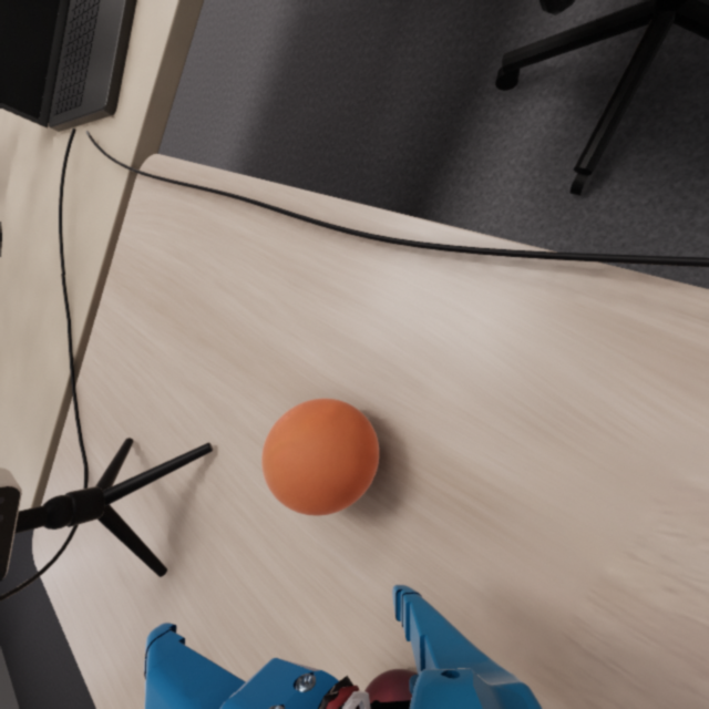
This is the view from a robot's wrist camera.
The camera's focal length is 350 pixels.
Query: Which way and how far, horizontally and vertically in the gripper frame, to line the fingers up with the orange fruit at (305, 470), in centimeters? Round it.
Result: Left by 3 centimeters; up by 5 centimeters.
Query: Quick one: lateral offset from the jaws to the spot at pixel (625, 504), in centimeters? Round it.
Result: Right by 13 centimeters.
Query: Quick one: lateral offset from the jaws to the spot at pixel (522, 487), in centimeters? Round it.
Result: Right by 9 centimeters.
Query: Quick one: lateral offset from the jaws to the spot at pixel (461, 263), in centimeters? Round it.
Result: Right by 7 centimeters.
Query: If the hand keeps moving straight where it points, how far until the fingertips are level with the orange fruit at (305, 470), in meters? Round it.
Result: Approximately 0.03 meters.
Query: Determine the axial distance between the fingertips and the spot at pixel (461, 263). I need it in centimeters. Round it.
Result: Approximately 5 centimeters.
